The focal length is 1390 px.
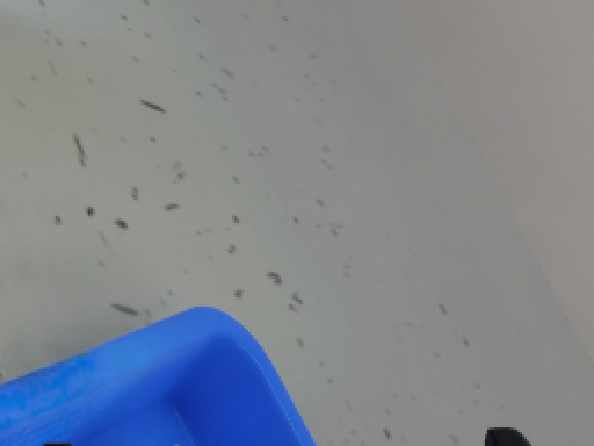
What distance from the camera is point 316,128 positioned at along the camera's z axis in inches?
26.11

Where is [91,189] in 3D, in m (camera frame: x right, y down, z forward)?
(-0.068, -0.011, 0.463)

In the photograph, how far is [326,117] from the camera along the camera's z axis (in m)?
0.682

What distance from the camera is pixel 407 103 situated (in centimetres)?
80.4

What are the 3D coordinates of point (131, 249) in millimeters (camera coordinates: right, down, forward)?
(-55, 9, 465)

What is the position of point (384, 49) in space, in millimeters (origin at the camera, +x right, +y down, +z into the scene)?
(51, -102, 818)

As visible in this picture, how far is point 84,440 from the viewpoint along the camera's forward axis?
15.08 inches

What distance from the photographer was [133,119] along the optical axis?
512mm

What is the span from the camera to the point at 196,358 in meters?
0.421

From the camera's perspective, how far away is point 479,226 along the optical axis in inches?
31.57

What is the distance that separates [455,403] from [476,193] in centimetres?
21.8

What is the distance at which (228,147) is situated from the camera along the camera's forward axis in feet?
1.868

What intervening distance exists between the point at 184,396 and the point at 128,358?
6.3 centimetres

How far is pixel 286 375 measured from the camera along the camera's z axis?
51.4cm
